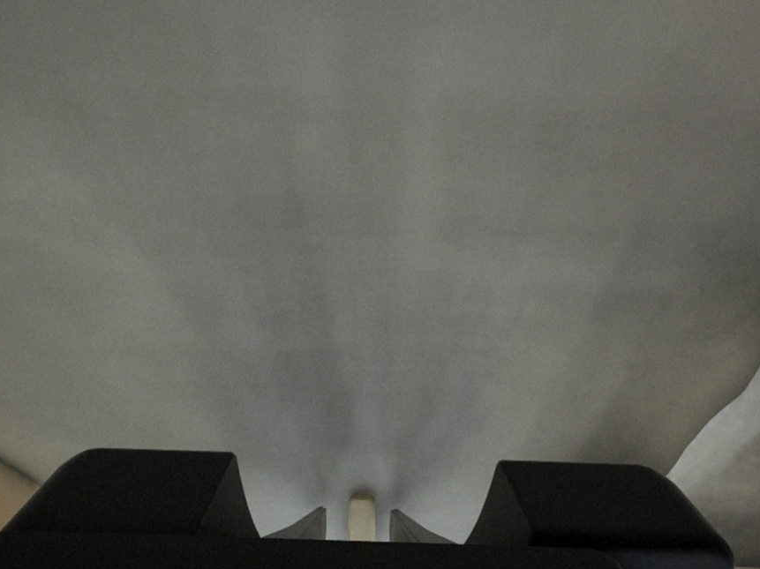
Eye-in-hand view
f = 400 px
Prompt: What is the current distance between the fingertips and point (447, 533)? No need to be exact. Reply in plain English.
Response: Point (447, 533) sits 4 centimetres from the gripper's fingertips.

